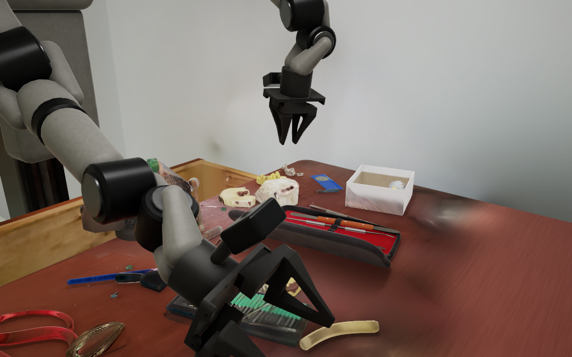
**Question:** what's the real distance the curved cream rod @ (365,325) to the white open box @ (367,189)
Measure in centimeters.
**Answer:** 31

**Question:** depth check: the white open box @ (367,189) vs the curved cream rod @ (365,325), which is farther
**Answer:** white open box

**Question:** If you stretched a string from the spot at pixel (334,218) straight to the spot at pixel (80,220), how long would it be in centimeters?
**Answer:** 50

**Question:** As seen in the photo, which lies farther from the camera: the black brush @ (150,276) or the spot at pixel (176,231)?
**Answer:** black brush @ (150,276)

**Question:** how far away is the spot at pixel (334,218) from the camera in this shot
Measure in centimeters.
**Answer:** 70

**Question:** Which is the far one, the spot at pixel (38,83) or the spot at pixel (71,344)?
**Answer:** spot at pixel (38,83)

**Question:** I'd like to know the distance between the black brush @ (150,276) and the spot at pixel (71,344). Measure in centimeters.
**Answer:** 13

